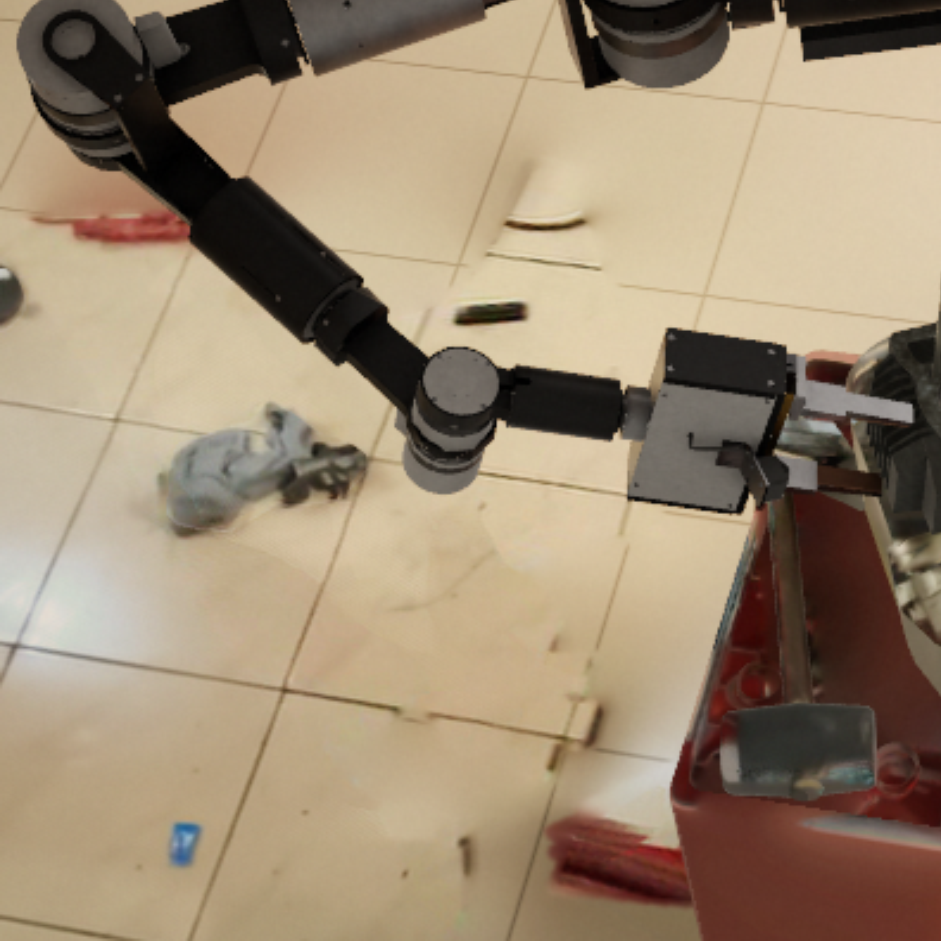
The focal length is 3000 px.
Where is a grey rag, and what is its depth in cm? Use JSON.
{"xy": [281, 443], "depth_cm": 327.6}
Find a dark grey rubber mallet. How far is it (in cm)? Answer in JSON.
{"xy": [780, 761], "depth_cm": 204.9}
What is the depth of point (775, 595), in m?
2.16
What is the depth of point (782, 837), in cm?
209.6
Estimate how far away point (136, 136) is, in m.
2.03
